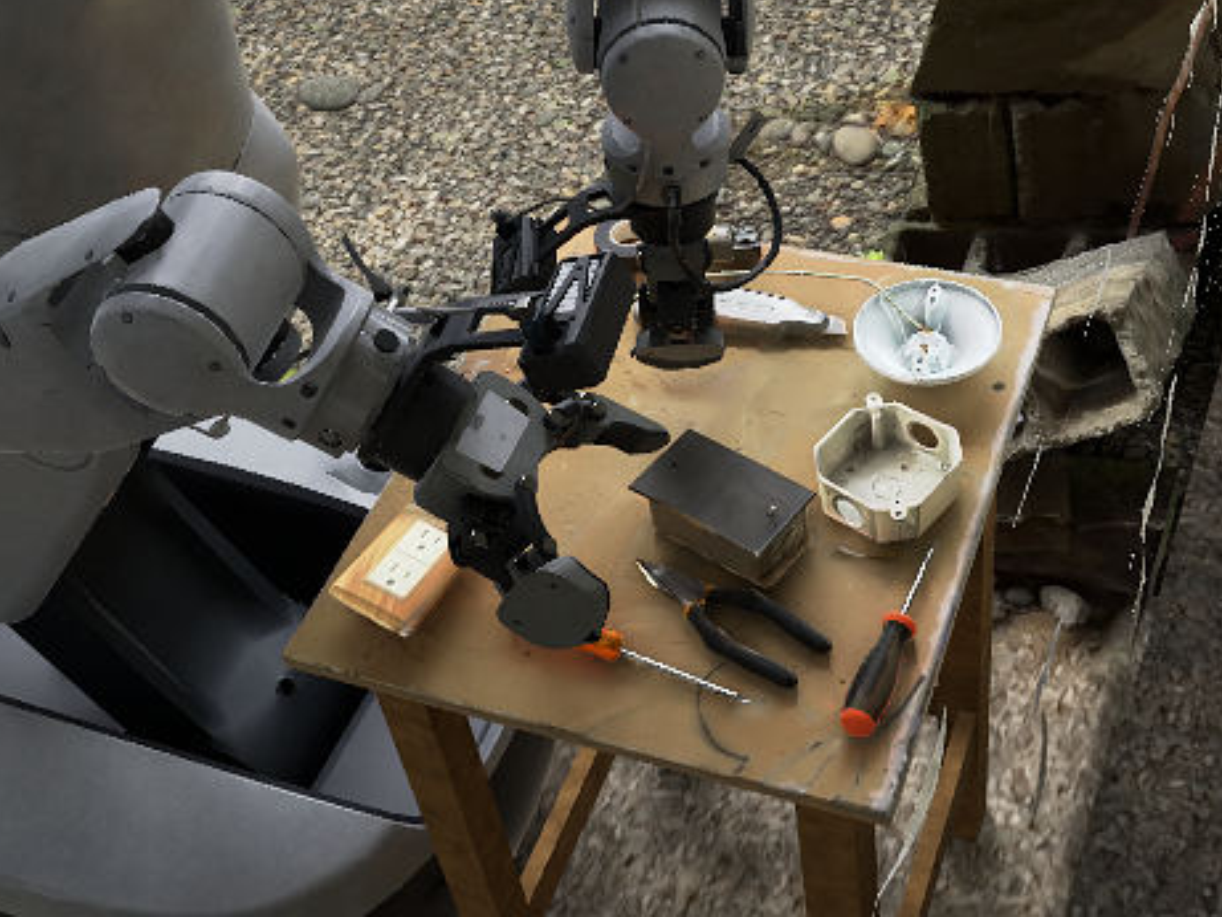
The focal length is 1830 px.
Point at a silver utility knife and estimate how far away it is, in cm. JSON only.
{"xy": [735, 306], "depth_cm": 139.0}
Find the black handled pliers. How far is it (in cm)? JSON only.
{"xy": [687, 600], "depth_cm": 120.8}
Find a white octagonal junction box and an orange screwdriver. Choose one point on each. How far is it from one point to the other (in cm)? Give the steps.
White octagonal junction box: pixel (862, 470), depth ≈ 127.9 cm
Orange screwdriver: pixel (608, 642), depth ≈ 117.6 cm
Offset across the image ≈ 20.5 cm
Depth offset = 127.9 − 117.6 = 10.3 cm
Straight-line distance = √(offset across the image² + depth offset²) = √(20.5² + 10.3²) = 22.9 cm
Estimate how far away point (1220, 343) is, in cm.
240.0
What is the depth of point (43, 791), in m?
1.578
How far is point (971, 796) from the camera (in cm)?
179.4
